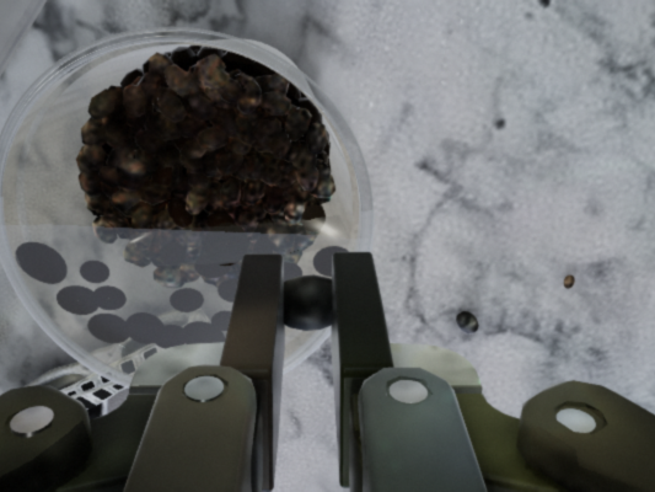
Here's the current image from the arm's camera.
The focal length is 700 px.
1. How far would I have to move to get from the clear cup at x=105, y=278 to the point at x=256, y=418 in a straight line?
11.0 cm
2. Distance of the point at x=639, y=52 from the lens?
27.9 cm
3. Which is at a greater distance from the camera, the clear cup at x=105, y=278 or the point at x=631, y=75?
the point at x=631, y=75
4. Which one's nearer, the point at x=9, y=486 or the point at x=610, y=212?
the point at x=9, y=486
5. Do you think the point at x=55, y=363 or the point at x=256, y=418 is closer to the camera?
the point at x=256, y=418
6. need distance the point at x=639, y=52 to the point at x=9, y=486
27.9 cm
7. Please tell me the depth of the point at x=574, y=411 as seen from the camera.
7.9 cm
8. From the point at x=610, y=212, how far is the point at x=574, y=411?
24.9 cm
